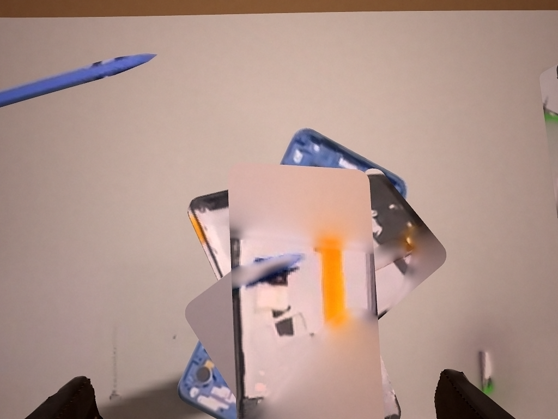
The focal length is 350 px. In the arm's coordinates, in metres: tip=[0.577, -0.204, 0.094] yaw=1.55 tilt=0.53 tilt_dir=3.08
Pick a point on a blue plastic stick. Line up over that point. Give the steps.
Blue plastic stick: at (47, 86)
Spot straight below the gripper: (263, 308)
Gap right in the picture ≈ -0.133 m
Gap up in the picture ≈ 0.131 m
Picture right, in the arm's axes = (cos(yaw), sin(yaw)) = (cos(1.55), sin(1.55)) = (0.021, 1.000)
Picture up, in the arm's axes = (-sin(yaw), cos(yaw)) = (-1.000, 0.021)
Move = gap right × picture right + gap up × picture up = -0.133 × (0.021, 1.000) + 0.131 × (-1.000, 0.021) = (-0.134, -0.130) m
Target = tip + move = (0.577, -0.204) + (-0.134, -0.130) = (0.443, -0.334) m
Distance to move = √((-0.134)² + (-0.130)²) = 0.187 m
Already lined up (within 0.02 m)? 0.187 ≥ 0.02, so no
